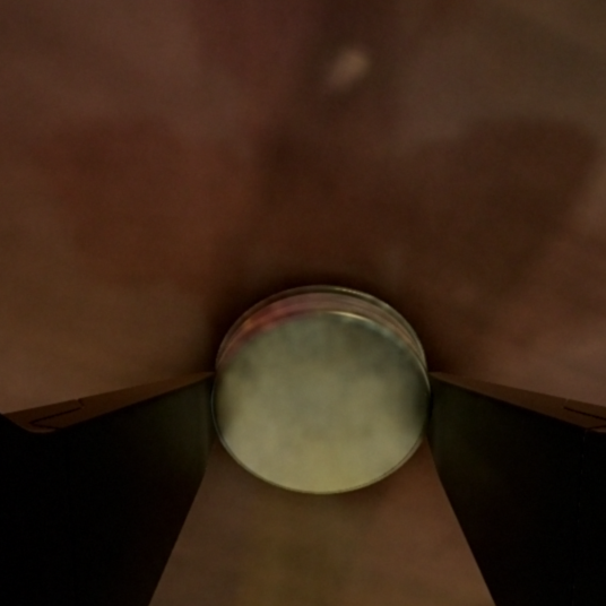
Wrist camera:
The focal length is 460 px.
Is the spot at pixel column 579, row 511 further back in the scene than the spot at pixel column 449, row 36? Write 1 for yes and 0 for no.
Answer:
0
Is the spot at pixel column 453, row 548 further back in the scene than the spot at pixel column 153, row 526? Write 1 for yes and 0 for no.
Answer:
1
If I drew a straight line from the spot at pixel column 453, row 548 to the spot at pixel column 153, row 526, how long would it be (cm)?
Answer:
8.9 cm
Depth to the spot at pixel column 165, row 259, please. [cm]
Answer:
I'd say 9.3 cm.
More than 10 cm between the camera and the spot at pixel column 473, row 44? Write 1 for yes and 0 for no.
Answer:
0
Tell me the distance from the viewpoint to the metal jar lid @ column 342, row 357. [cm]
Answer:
It's roughly 8.4 cm from the lens.
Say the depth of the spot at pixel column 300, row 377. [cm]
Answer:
I'd say 8.6 cm.
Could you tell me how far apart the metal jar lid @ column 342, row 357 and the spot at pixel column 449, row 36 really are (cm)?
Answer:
approx 5.8 cm
